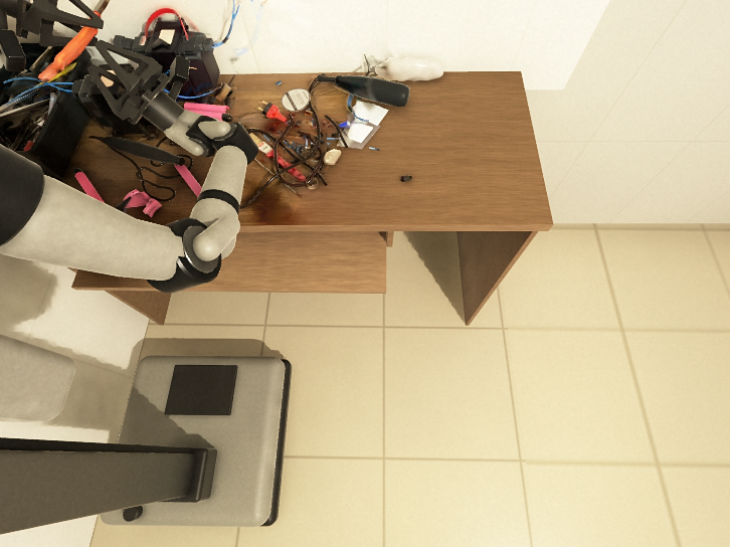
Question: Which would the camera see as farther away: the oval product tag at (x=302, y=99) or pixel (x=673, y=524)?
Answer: pixel (x=673, y=524)

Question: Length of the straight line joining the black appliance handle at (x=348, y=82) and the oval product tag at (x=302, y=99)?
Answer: 0.120 m

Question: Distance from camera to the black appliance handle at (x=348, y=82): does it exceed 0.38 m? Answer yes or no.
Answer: yes

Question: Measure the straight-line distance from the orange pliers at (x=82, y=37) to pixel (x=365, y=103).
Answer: 0.563 m

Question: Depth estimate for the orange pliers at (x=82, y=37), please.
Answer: 0.625 m

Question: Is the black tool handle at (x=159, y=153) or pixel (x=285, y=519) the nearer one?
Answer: the black tool handle at (x=159, y=153)

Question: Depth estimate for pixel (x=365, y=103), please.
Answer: 0.969 m

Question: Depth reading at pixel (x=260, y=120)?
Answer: 0.954 m

